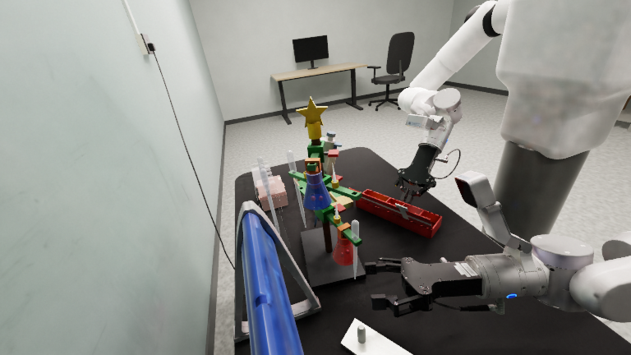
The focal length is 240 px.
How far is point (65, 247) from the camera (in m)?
0.480
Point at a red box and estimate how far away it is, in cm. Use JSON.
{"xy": [427, 223], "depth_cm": 54.8}
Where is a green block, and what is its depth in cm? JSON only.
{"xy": [330, 211], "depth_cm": 49.3}
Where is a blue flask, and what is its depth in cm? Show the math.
Position in the image: (320, 201)
Edge pixels: (317, 173), (317, 210)
Size in pixels = 210 − 173 = 37 px
Actual size ≈ 6.3 cm
Depth = focal length × actual size / size in pixels = 240 × 6.3 / 37 = 40.9 cm
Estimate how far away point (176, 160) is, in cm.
126.2
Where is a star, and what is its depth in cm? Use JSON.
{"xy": [313, 125], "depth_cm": 40.3}
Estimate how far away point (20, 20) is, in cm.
50.4
